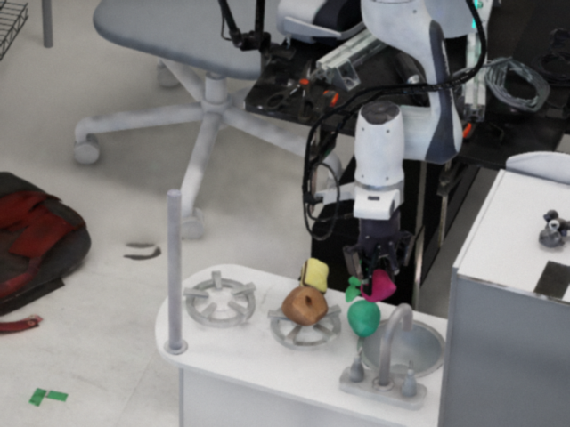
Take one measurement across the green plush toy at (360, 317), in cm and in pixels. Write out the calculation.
True size ≈ 6.2 cm
Edge pixels: (347, 313), (379, 323)
Size in the image = sqrt((379 - 347)^2 + (323 - 313)^2) = 34 px
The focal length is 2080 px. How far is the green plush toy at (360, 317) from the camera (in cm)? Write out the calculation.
Depth = focal length * true size / size in the image = 2080 * 6.2 / 34 = 379.3 cm
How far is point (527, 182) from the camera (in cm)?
360.5
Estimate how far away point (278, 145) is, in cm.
489.3
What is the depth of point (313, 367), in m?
3.780
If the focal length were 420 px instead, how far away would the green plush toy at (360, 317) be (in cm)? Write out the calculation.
Depth = focal length * true size / size in the image = 420 * 6.2 / 34 = 76.6 cm
